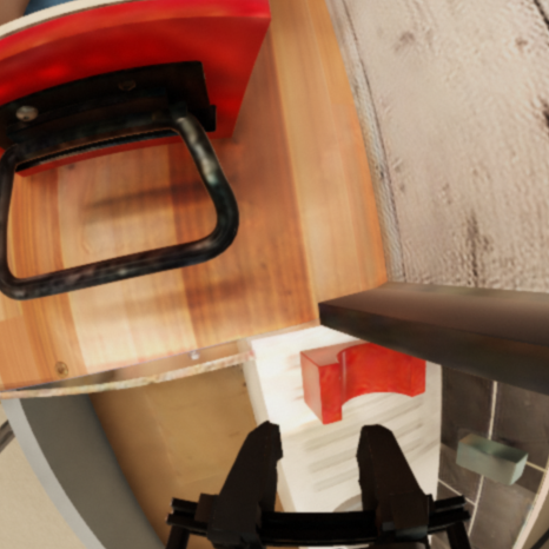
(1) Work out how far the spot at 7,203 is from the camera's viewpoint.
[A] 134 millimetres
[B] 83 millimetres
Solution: B
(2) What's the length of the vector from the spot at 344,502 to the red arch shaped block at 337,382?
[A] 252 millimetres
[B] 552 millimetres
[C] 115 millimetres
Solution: C
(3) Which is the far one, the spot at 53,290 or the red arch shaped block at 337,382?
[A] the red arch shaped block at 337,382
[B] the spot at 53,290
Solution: A
